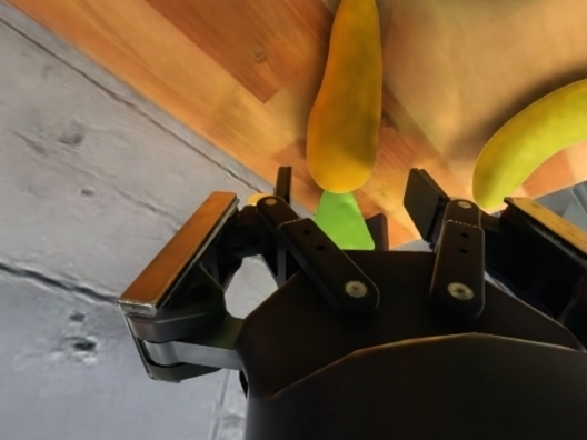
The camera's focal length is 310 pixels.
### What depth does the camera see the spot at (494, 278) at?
roughly 12.5 cm

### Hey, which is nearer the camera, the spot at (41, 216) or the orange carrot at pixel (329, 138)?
the spot at (41, 216)

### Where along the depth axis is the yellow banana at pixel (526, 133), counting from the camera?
roughly 16.6 cm

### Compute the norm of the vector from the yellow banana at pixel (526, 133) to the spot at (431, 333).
roughly 14.9 cm

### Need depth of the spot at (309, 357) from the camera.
roughly 6.7 cm

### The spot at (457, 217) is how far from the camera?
roughly 11.4 cm

